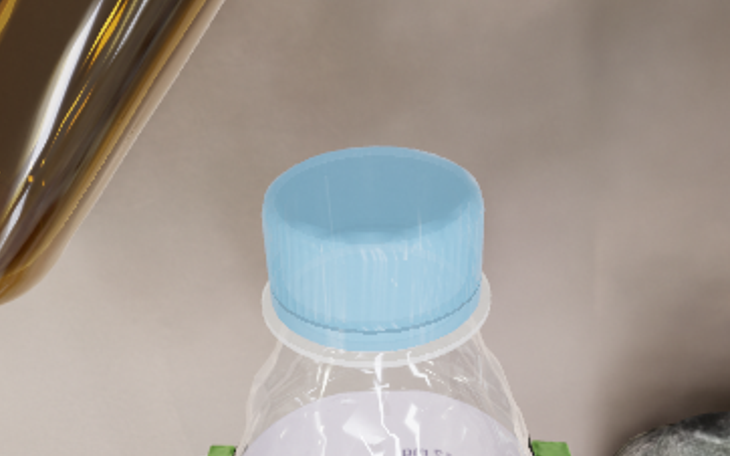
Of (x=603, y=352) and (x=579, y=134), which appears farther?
(x=603, y=352)

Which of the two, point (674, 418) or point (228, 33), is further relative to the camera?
point (674, 418)

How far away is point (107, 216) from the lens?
0.698ft

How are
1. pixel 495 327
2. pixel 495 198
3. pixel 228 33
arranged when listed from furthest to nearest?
pixel 495 327 > pixel 495 198 > pixel 228 33

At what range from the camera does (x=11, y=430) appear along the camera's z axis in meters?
0.256

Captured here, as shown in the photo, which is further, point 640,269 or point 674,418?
point 674,418

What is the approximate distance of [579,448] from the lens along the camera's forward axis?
251 millimetres

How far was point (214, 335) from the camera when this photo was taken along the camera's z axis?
0.763 ft

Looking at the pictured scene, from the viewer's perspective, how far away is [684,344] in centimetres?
22.8

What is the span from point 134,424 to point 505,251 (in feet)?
0.424

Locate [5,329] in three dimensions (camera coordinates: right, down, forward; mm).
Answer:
(-105, 30, 234)

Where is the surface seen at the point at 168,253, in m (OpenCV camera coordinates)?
(-0.053, 0.007, 0.218)

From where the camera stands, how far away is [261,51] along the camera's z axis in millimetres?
188

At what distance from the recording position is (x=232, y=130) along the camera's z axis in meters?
0.198

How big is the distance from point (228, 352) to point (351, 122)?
8.2cm

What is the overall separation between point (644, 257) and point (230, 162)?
0.110 meters

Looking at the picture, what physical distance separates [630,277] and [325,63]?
9.9cm

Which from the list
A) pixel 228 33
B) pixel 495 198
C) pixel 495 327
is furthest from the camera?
pixel 495 327

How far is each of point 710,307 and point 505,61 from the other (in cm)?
9.3

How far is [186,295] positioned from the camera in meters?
0.225

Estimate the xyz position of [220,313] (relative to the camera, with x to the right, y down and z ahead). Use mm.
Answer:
(-41, 24, 228)

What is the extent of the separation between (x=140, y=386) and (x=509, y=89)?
5.53 inches

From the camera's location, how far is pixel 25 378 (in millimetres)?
244
